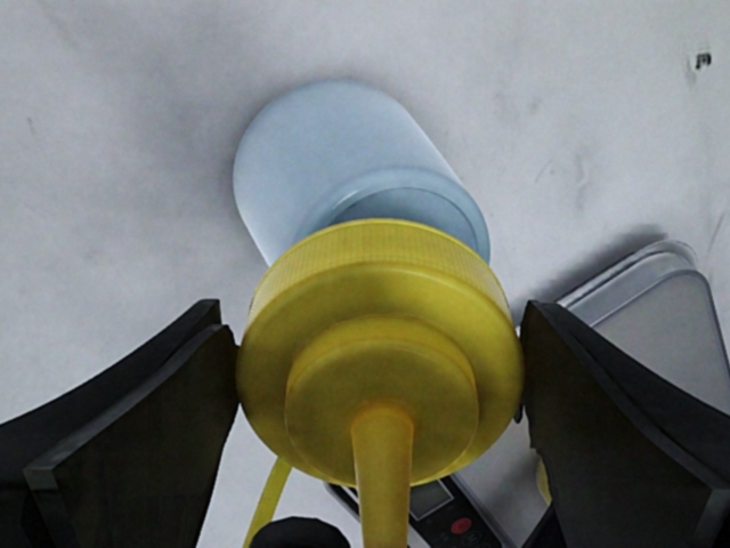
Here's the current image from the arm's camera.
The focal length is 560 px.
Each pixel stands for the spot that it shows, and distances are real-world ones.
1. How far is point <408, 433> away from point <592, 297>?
Around 169 mm, point to point.
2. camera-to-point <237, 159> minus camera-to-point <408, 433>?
97 mm.
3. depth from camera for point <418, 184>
The camera is 137 mm from point <418, 184>.
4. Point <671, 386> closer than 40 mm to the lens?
Nope.
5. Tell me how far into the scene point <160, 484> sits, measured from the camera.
Looks like 84 mm.
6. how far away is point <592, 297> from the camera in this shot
Approximately 244 mm.
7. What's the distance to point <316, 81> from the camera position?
Roughly 198 mm.
